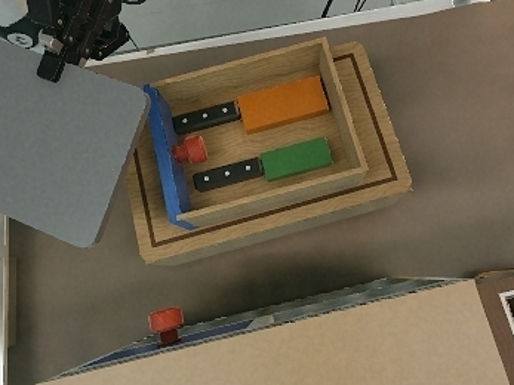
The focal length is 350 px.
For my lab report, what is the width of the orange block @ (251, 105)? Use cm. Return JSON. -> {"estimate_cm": 4.8}
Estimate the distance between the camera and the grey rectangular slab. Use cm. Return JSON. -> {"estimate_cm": 33.7}
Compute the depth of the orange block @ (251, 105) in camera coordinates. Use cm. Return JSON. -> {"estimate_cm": 41.8}
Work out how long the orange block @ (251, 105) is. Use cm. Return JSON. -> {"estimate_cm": 10.3}
